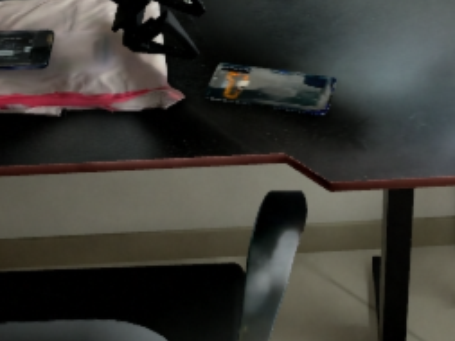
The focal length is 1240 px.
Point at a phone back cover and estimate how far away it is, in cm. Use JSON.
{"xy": [294, 83], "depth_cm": 156.8}
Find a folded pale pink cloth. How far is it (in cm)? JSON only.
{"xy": [92, 81], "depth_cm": 155.9}
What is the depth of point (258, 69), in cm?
158.9
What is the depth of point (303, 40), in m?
1.642
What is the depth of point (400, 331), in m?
2.077
